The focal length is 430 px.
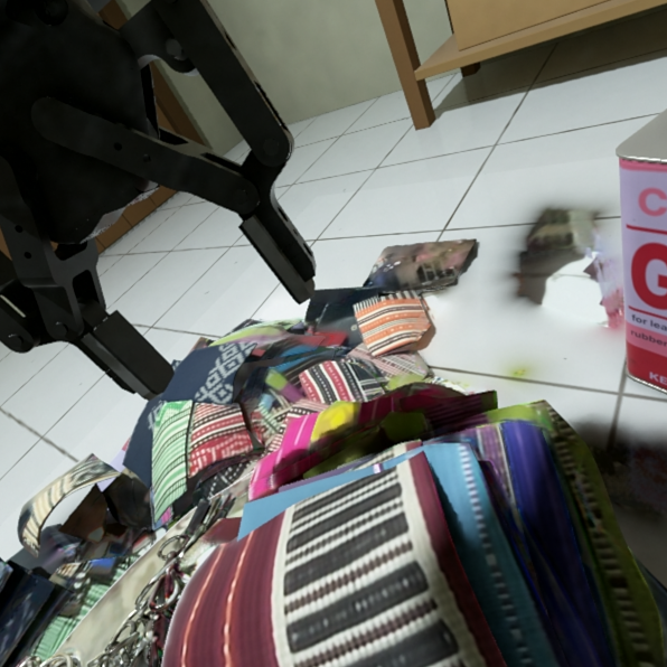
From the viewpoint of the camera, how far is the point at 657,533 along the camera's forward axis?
334mm

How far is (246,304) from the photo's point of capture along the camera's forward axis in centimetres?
88.4

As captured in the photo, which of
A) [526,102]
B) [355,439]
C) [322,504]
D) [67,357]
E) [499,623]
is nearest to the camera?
[499,623]

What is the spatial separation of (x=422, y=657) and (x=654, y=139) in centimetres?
33.6

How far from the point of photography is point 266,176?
0.149 m

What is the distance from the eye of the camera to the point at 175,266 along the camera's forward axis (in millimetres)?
1230

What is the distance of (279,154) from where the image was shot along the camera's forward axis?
14.1 cm

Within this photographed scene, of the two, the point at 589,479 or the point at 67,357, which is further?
the point at 67,357

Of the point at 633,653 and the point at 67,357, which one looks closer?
the point at 633,653

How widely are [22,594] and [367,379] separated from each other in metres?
0.442

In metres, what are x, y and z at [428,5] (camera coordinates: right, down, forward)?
(0.287, -0.996, 1.311)

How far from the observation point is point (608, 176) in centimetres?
67.8

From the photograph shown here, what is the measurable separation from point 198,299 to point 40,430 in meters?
0.410

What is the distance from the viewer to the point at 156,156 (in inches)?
5.35

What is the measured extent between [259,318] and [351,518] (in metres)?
0.693

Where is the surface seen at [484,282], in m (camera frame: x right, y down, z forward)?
(0.217, -0.074, 0.625)

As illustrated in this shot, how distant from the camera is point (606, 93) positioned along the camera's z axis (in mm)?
876

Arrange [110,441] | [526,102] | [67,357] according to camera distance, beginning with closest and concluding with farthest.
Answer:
[110,441]
[526,102]
[67,357]

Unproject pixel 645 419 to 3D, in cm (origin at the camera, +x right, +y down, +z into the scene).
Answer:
(28.5, 7.8, 39.7)

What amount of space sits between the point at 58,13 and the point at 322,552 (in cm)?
18.5

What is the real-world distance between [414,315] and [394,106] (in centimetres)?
110.7

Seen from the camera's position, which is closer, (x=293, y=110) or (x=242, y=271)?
(x=242, y=271)

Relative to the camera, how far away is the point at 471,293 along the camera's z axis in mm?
619
